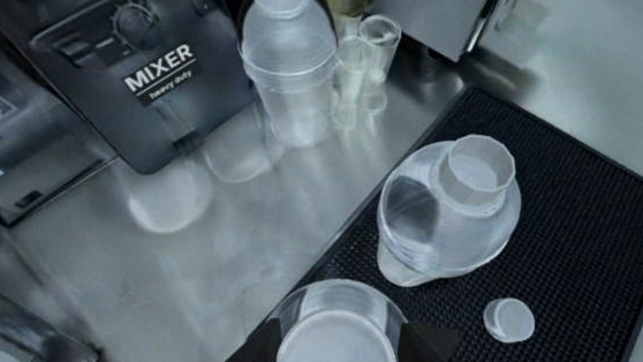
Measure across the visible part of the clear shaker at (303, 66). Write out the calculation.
Actual size ≈ 9.0 cm
Edges: (243, 66), (337, 66)
Apparent size = 337 − 243 = 94 px
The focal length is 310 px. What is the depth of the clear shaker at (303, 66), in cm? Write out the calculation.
Distance = focal length × actual size ÷ apparent size = 310 × 9.0 ÷ 94 = 29.7 cm
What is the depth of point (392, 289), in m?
0.334
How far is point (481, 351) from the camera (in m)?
0.309
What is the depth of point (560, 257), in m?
0.347
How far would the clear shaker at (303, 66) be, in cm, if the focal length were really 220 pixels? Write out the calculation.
Distance = focal length × actual size ÷ apparent size = 220 × 9.0 ÷ 94 = 21.1 cm
